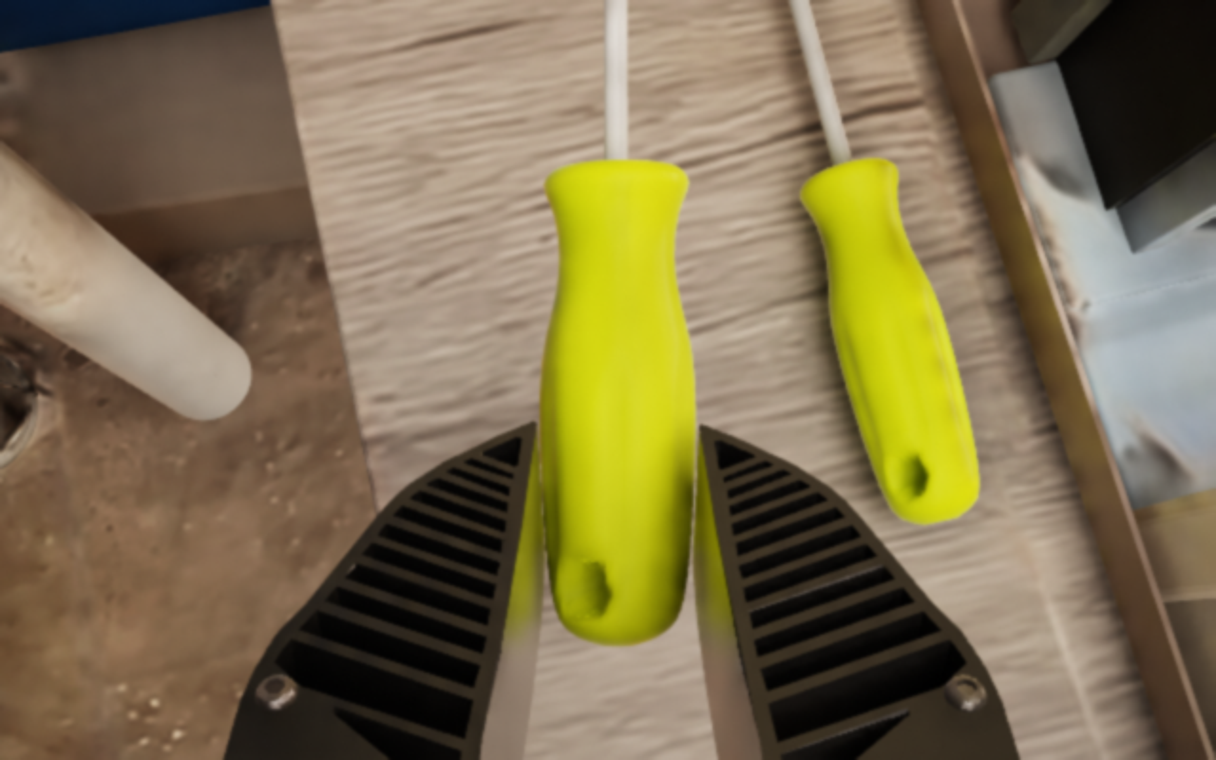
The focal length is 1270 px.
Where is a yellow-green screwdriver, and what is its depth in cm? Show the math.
Position in the image: (641, 557)
Edges: (549, 322), (685, 322)
Size in pixels = 685 - 549 = 136 px
Physical size ≈ 1.7 cm
Distance from the camera = focal length * physical size / size in pixels = 1270 * 1.7 / 136 = 15.9 cm
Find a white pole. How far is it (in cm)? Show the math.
Position in the image: (84, 263)
Edges: (61, 341), (134, 255)
Size in pixels = sqrt((134 - 61)^2 + (341 - 255)^2) = 113 px
Physical size ≈ 7.0 cm
Distance from the camera = focal length * physical size / size in pixels = 1270 * 7.0 / 113 = 78.7 cm
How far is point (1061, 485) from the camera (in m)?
0.322
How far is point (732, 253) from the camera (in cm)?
32.7
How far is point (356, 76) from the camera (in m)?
0.328
